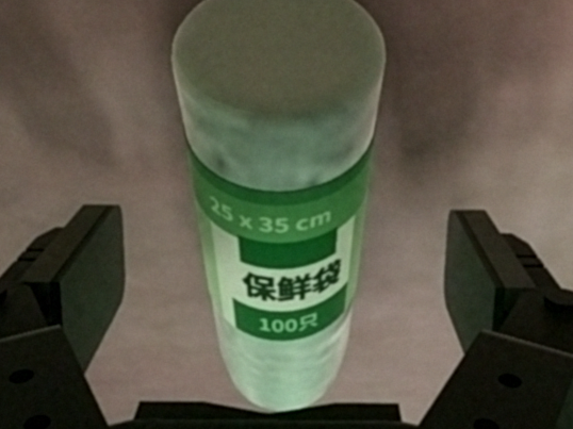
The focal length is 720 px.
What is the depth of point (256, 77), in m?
0.11
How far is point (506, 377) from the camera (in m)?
0.08
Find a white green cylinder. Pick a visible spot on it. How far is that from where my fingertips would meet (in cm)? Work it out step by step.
Where the fingertips would meet: pixel (285, 249), depth ≈ 15.2 cm
White green cylinder: pixel (292, 159), depth ≈ 11.3 cm
Forward = object depth - fingertip depth = 11.3 - 15.2 = -3.9 cm
Right of the fingertips ≈ 0.3 cm
Down from the fingertips ≈ -2.2 cm
Distance = √(forward² + right² + down²) = √((-3.9)² + 0.3² + (-2.2)²) = 4.5 cm
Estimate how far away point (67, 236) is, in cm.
12.9
